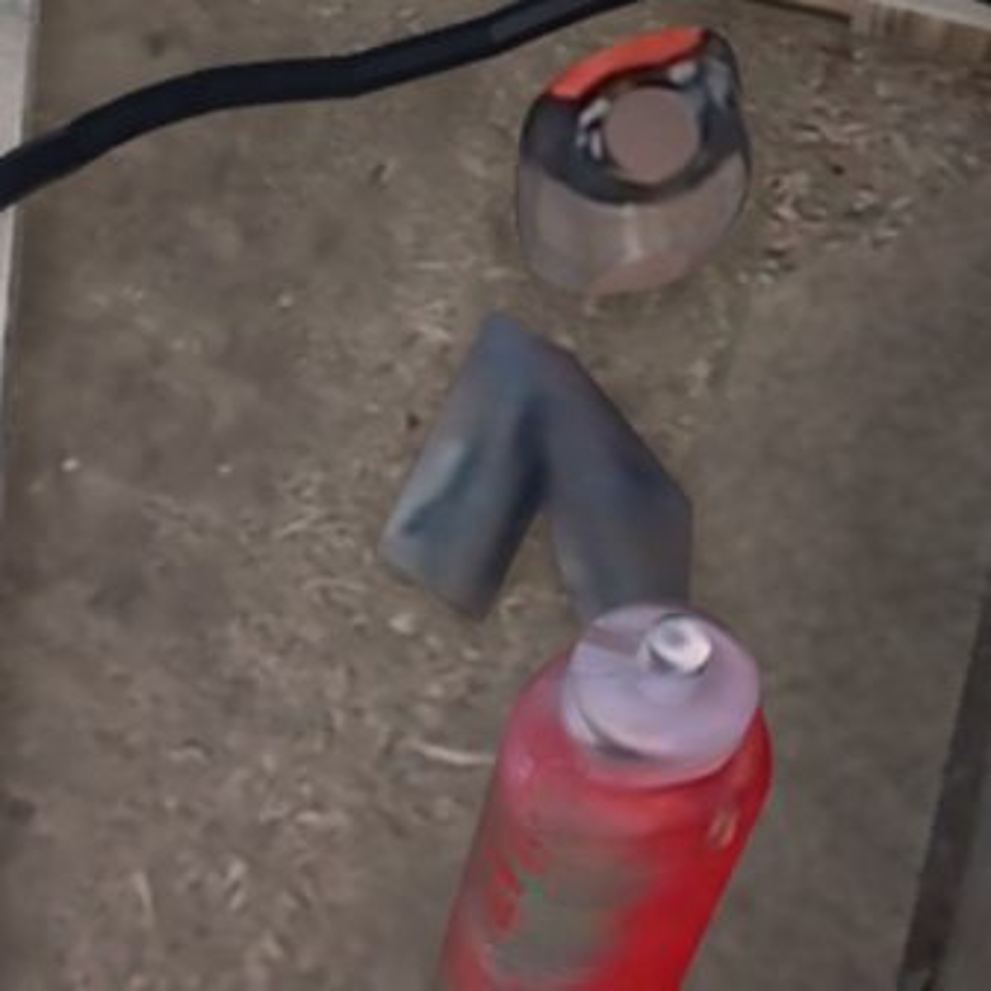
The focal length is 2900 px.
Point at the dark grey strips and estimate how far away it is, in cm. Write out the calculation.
Position in the image: (576, 446)
Edge pixels: (427, 439), (689, 565)
Size in the image = sqrt((689 - 427)^2 + (565 - 439)^2) = 291 px
True size ≈ 8.8 cm
Distance from the camera = focal length * true size / size in the image = 2900 * 8.8 / 291 = 87.7 cm
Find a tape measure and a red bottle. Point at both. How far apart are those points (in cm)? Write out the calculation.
Tape measure: pixel (623, 219), depth ≈ 89.6 cm
Red bottle: pixel (629, 824), depth ≈ 65.6 cm
Difference in the image plane ≈ 15.8 cm
Depth difference = 89.6 - 65.6 = 24.0 cm
Total distance = sqrt(difference in the image plane^2 + depth difference^2) = sqrt(15.8^2 + 24.0^2) = 28.7 cm
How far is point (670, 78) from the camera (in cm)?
92.6
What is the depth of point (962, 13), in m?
0.958
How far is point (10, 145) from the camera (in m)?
0.947
